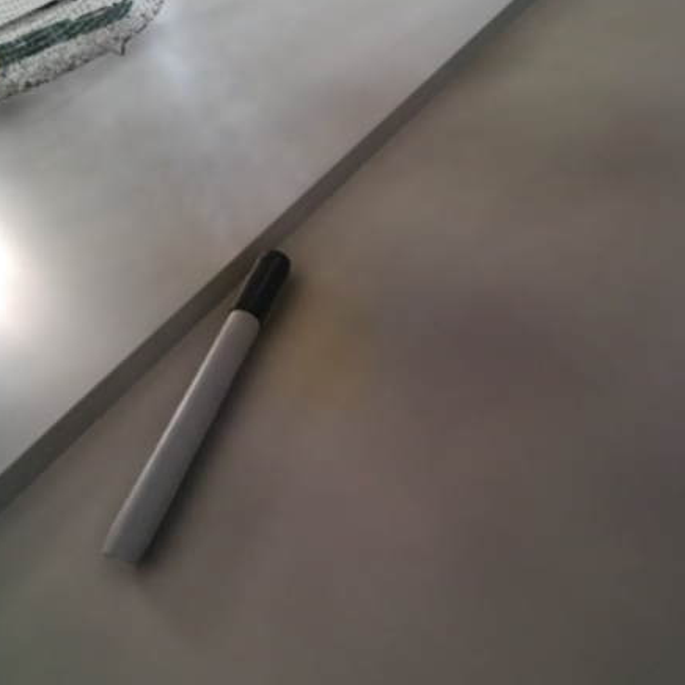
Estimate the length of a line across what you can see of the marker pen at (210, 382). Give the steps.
True size ≈ 14.0 cm
Edge pixels: (116, 562), (279, 251)
Apparent size = √((279 - 116)² + (562 - 251)²) = 351 px
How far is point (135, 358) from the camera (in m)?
0.244
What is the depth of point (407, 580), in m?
0.160
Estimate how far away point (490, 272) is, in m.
0.231
